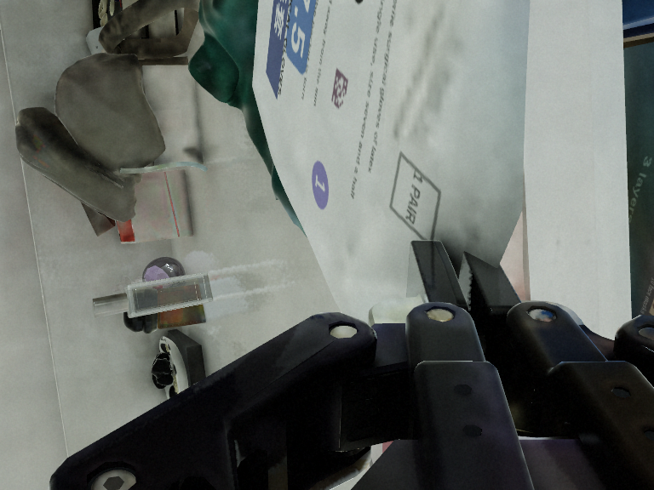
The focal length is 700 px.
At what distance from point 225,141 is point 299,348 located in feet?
1.698

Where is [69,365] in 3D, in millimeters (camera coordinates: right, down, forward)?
(-301, 141, 819)

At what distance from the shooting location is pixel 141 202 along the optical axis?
0.729 metres

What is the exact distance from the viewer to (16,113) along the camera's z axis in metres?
0.768

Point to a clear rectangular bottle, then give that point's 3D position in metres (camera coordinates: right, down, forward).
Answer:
(155, 293), at (-0.171, 0.049, 0.697)

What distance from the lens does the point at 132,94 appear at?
620 mm

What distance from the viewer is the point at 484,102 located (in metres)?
0.138

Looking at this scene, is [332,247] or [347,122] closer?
[347,122]

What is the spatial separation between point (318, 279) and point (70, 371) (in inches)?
18.47

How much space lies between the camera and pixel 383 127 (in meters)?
0.177

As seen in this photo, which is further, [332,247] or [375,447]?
[375,447]

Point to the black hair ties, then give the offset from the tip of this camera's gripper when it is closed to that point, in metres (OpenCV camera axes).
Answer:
(163, 378), offset (-0.215, 0.144, 0.625)

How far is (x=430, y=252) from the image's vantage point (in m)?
0.160

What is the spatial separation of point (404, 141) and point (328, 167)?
0.048m

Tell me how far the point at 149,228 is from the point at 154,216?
0.014 meters

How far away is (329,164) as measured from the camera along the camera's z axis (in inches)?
8.35

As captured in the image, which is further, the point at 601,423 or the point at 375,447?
the point at 375,447

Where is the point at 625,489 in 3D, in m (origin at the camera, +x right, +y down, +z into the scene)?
(0.036, 0.029, 0.084)

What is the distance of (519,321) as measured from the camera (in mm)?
124
